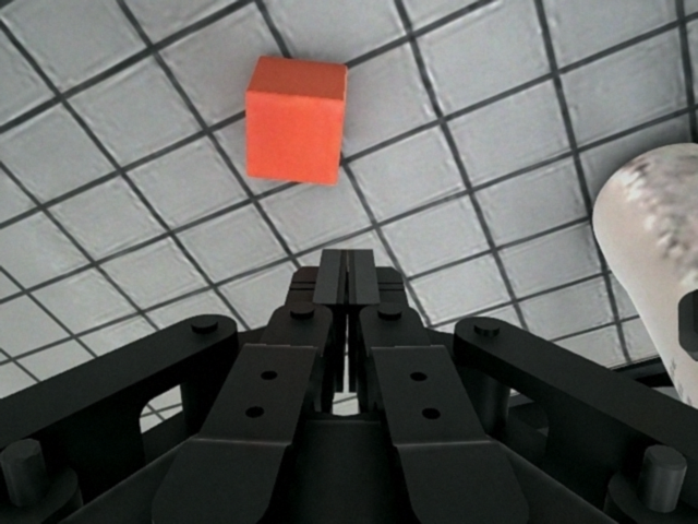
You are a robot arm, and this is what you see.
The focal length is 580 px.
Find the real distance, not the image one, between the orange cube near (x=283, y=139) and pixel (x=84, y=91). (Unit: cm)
about 9.2 centimeters
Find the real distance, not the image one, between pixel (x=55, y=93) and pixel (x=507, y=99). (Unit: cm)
about 18.7 centimeters
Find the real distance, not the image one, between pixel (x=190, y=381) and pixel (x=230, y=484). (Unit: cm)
about 4.9 centimeters
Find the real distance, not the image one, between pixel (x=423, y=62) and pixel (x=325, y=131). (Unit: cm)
about 5.3 centimeters
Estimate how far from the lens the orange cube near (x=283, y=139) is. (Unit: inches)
about 8.5 inches
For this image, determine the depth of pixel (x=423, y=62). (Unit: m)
about 0.231 meters
